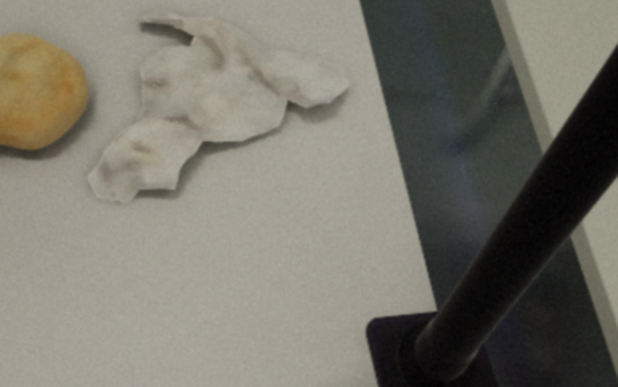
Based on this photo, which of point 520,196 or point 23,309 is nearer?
point 520,196

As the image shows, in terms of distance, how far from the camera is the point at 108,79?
809 millimetres

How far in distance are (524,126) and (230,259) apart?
1.16m

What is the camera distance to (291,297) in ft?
2.43

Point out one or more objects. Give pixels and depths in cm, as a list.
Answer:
- white crumpled scrap (239, 89): 80.6 cm

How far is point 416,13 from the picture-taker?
74.83 inches

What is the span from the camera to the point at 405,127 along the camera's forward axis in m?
1.76

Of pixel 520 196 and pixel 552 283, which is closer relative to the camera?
pixel 520 196

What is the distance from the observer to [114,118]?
0.79 metres

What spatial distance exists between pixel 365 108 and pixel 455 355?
0.25 m

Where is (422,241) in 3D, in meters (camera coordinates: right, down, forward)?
(0.186, 0.079, 1.655)

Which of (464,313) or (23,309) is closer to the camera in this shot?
(464,313)

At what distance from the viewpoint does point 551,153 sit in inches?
19.20

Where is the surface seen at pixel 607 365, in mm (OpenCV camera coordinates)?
(469, 270, 1597)

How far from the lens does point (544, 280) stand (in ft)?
5.43

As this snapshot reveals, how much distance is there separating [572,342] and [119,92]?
103.2 cm

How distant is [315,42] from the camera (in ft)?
2.83

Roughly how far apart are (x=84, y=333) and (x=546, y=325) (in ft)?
3.49
